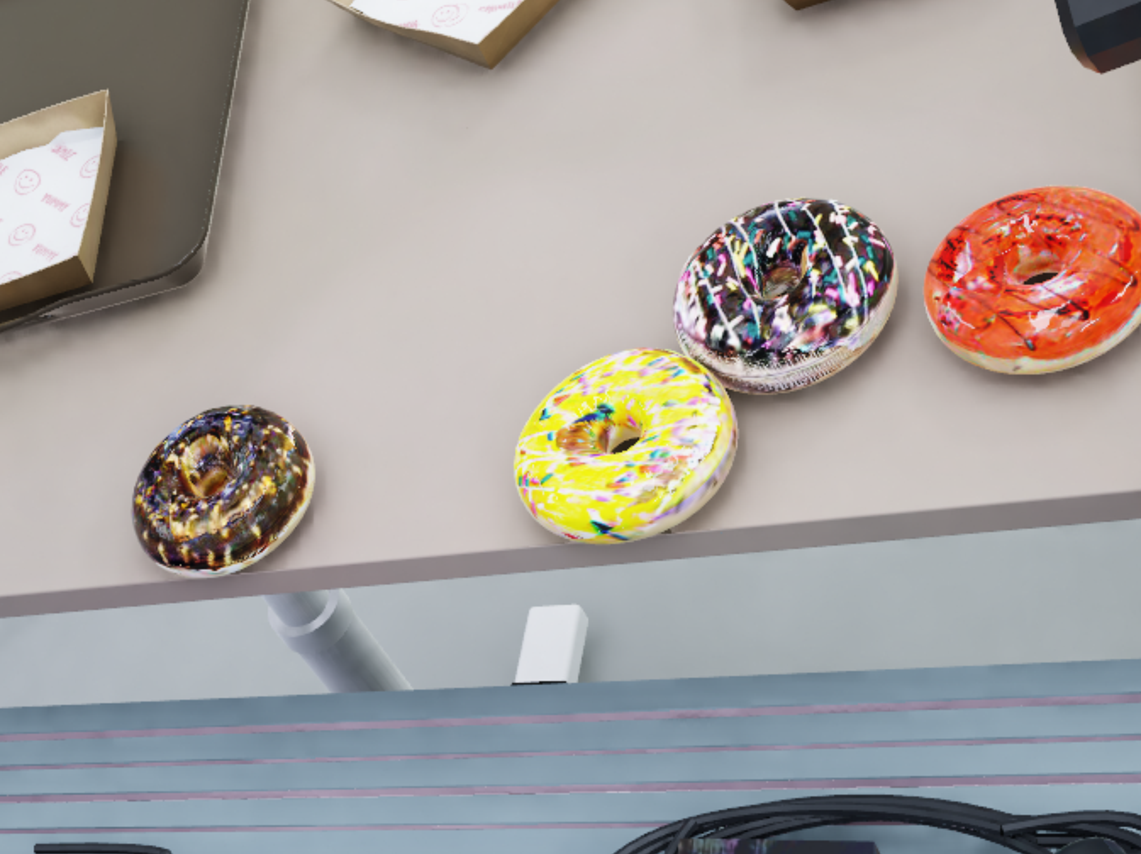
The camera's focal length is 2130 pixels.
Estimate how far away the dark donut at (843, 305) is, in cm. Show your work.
Physical size: about 10.0 cm
Edges: (681, 347), (889, 243)
Apparent size = sqrt((889 - 681)^2 + (347 - 243)^2) = 233 px
Distance from the camera = focal length * physical size / apparent size = 2130 * 10.0 / 233 = 91.4 cm
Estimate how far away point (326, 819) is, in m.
1.08
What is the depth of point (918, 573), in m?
1.94
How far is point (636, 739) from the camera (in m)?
1.03
